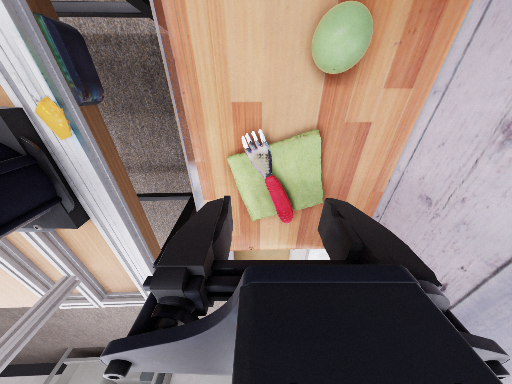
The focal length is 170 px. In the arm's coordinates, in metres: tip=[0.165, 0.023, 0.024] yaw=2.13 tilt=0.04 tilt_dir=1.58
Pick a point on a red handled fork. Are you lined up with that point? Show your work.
Red handled fork: pixel (284, 205)
Where the gripper would land: (263, 155)
Error right in the picture ≈ 0.026 m
Error up in the picture ≈ -0.061 m
Picture right, in the arm's axes = (cos(yaw), sin(yaw)) = (cos(2.13), sin(2.13)) = (-0.531, 0.848)
Picture up, in the arm's axes = (-sin(yaw), cos(yaw)) = (-0.848, -0.531)
Move = error right × picture right + error up × picture up = 0.026 × (-0.531, 0.848) + (-0.061) × (-0.848, -0.531) = (0.038, 0.054) m
New position = tip + move = (0.165, 0.023) + (0.038, 0.054) = (0.203, 0.077) m
Length of the move = √(0.038² + 0.054²) = 0.066 m
Lined up (within 0.02 m)? 0.066 ≥ 0.02, so no
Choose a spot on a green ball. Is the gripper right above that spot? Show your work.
Green ball: pixel (351, 33)
Where the gripper would land: (263, 155)
Error right in the picture ≈ 0.054 m
Error up in the picture ≈ 0.094 m
Picture right, in the arm's axes = (cos(yaw), sin(yaw)) = (cos(2.13), sin(2.13)) = (-0.531, 0.848)
Picture up, in the arm's axes = (-sin(yaw), cos(yaw)) = (-0.848, -0.531)
Move = error right × picture right + error up × picture up = 0.054 × (-0.531, 0.848) + 0.094 × (-0.848, -0.531) = (-0.108, -0.004) m
New position = tip + move = (0.165, 0.023) + (-0.108, -0.004) = (0.057, 0.019) m
Length of the move = √((-0.108)² + (-0.004)²) = 0.108 m
Lined up (within 0.02 m)? 0.108 ≥ 0.02, so no
